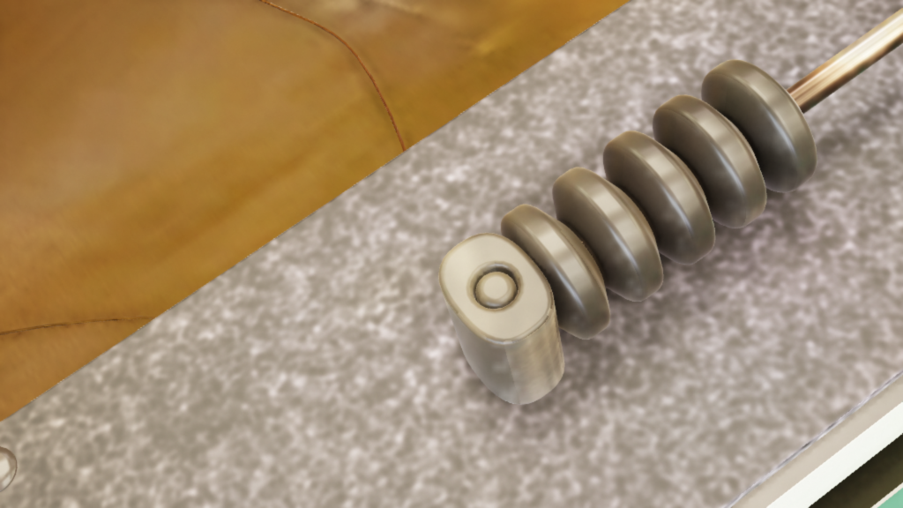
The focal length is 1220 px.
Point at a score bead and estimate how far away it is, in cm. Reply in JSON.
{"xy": [615, 242], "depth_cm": 23.7}
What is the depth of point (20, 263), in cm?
133.9
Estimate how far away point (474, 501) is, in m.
0.250
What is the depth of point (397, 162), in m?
0.292
